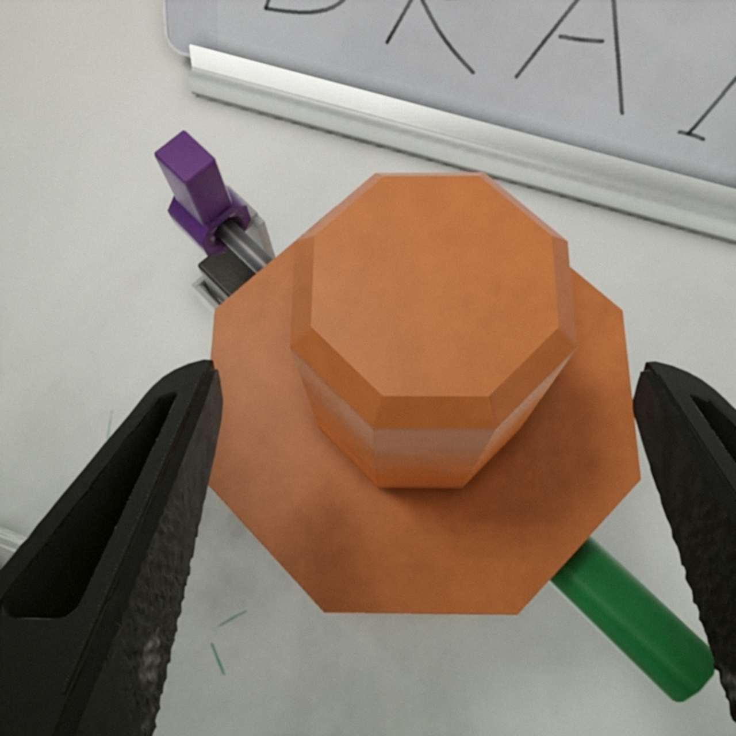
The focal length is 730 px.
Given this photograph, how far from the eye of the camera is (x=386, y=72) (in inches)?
12.41

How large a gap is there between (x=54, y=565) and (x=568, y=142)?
0.282m

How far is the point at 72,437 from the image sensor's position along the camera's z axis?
11.43 inches

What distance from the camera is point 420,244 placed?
0.124 m

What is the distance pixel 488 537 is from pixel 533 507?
1.3 cm

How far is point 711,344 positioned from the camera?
29.7 centimetres

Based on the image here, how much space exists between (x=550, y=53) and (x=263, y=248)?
5.76 inches

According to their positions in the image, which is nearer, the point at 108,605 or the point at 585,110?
the point at 108,605

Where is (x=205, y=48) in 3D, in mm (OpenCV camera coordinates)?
(-74, -145, 334)

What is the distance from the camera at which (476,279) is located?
4.77 inches

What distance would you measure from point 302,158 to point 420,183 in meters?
0.215

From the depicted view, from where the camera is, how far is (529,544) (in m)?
0.168

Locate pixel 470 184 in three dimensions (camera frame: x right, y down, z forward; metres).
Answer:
(0.018, -0.032, 0.127)

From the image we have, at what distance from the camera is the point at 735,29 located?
26.6cm

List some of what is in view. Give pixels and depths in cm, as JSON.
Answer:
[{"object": "purple-topped holder", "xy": [179, 156], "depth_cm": 19.1}, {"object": "orange hat-shaped lid", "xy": [376, 437], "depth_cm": 12.4}]

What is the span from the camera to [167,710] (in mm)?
258

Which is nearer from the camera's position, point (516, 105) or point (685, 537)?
point (685, 537)
